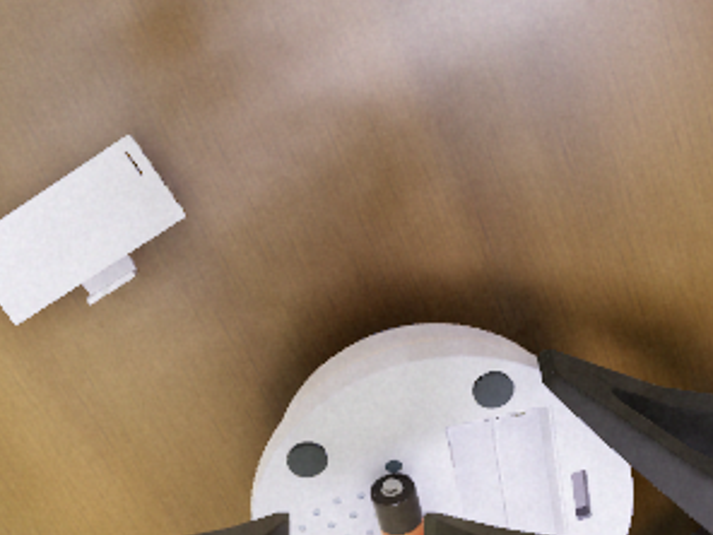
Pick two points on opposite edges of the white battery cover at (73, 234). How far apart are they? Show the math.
True span: about 3.0 cm
Edge pixels: (44, 190), (112, 291)
Span in the image = sqrt((112 - 44)^2 + (291 - 190)^2) = 122 px
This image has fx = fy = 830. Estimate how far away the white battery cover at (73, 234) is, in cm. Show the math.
Distance = focal length * true span / span in the image = 830 * 3.0 / 122 = 20.4 cm
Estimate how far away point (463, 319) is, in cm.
22.2
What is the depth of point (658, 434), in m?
0.167
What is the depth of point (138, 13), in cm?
19.2
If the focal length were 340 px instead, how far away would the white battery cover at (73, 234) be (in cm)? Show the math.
Distance = focal length * true span / span in the image = 340 * 3.0 / 122 = 8.4 cm
